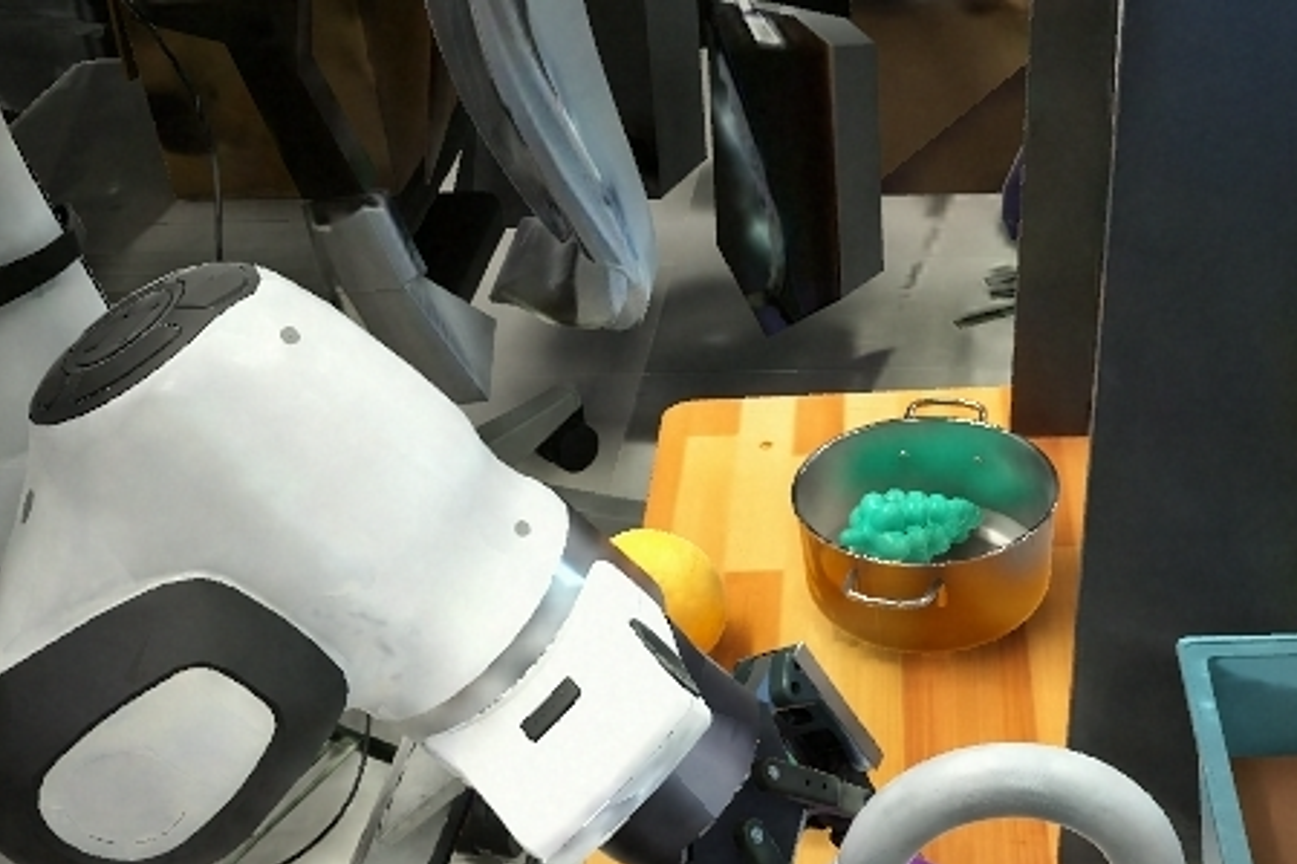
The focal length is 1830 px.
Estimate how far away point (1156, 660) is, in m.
0.690
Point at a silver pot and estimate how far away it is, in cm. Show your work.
Location: (902, 616)
Opposite edges: (800, 525), (1054, 525)
Size in pixels = 1054 - 800 = 254 px
Physical size ≈ 12.0 cm
Distance = focal length * physical size / size in pixels = 1830 * 12.0 / 254 = 86.5 cm
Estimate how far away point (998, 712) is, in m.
0.842
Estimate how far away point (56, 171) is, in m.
1.557
